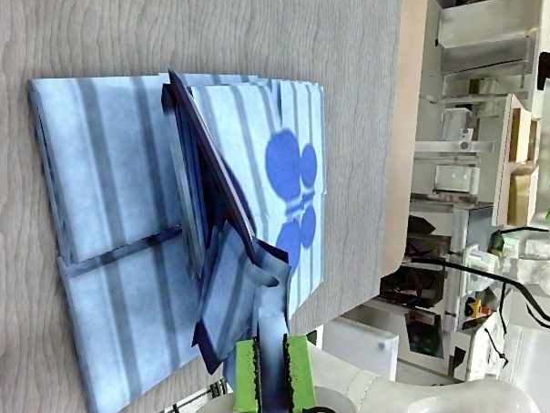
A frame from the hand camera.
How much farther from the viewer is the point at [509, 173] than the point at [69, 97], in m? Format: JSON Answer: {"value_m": 1.658}
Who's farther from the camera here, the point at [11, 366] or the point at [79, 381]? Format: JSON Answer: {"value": "point at [79, 381]"}
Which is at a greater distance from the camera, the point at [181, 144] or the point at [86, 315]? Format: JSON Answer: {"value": "point at [86, 315]"}
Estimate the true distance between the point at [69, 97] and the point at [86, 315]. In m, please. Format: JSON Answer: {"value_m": 0.099}
